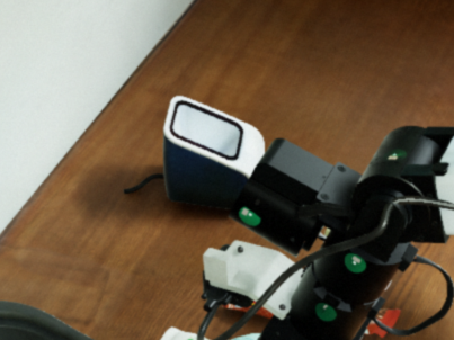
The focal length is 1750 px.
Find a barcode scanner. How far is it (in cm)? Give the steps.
Pixel: (206, 167)
Edges: (178, 201), (224, 113)
Size in pixels = √((224 - 178)² + (201 - 113)²) = 99 px
Actual size ≈ 11.0 cm
Depth = focal length × actual size / size in pixels = 1750 × 11.0 / 99 = 194.4 cm
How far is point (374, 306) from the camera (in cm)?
130.6
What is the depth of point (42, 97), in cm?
182.3
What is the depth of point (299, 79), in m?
2.098
